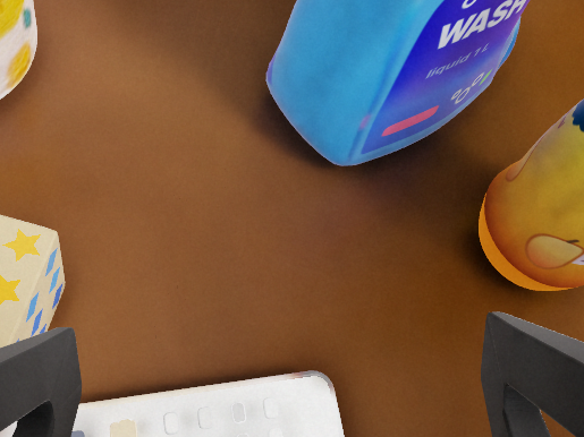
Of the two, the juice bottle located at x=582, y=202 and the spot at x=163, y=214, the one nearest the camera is the juice bottle located at x=582, y=202.
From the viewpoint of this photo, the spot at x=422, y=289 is 35.3 cm away.
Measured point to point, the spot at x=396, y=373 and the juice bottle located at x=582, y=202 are 10.9 cm apart.
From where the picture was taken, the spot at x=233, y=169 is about 36.0 cm away.
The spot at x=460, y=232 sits 37.2 cm from the camera.
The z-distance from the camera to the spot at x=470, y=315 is 35.2 cm.
